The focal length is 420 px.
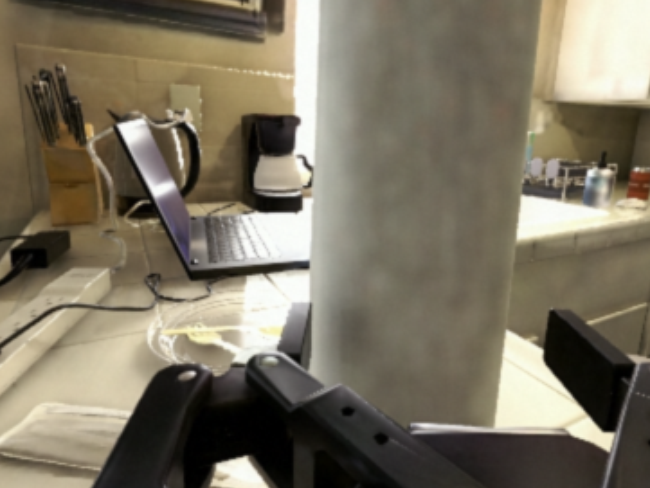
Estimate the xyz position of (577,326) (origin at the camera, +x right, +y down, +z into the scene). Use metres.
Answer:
(0.082, 0.025, 0.132)

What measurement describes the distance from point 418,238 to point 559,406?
328 millimetres

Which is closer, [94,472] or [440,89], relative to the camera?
[440,89]

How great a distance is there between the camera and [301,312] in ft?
0.459

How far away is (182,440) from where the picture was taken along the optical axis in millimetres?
86

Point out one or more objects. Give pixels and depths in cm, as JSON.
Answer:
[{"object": "black appliance", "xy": [276, 128], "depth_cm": 100.7}, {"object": "laptop", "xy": [252, 242], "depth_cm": 72.9}, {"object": "dish rack", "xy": [562, 197], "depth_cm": 135.4}]

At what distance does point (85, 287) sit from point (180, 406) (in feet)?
1.627

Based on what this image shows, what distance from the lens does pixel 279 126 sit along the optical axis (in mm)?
1007

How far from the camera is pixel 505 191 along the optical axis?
0.135 meters

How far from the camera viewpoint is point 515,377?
1.339ft

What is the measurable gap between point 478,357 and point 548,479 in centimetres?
7.4

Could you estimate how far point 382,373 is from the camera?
5.77 inches

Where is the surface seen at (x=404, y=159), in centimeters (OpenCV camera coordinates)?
(2.5, -2.7, 12.5)

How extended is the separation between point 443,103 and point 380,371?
9.1 centimetres

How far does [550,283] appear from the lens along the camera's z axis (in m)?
1.001

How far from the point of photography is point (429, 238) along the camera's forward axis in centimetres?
13.0

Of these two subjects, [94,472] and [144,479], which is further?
[94,472]
